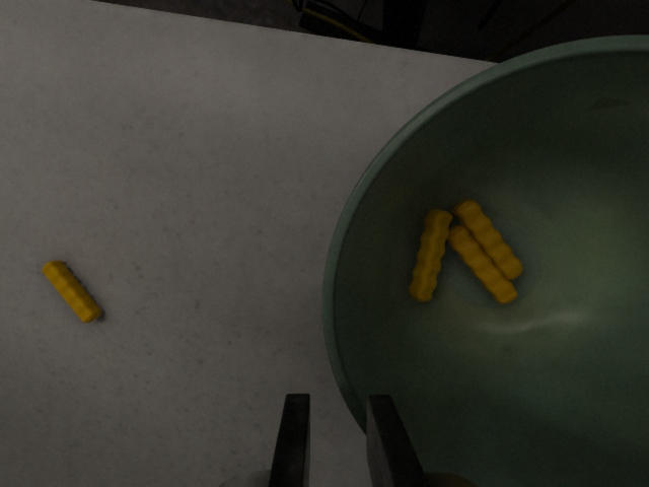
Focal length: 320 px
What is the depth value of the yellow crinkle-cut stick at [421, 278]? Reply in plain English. Maybe 6.8 in.
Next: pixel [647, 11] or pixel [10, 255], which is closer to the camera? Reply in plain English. Looks like pixel [10, 255].
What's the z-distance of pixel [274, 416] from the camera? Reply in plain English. Its depth is about 8.9 in.
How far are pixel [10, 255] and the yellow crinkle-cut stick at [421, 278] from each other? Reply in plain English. About 11.6 in, straight-line.
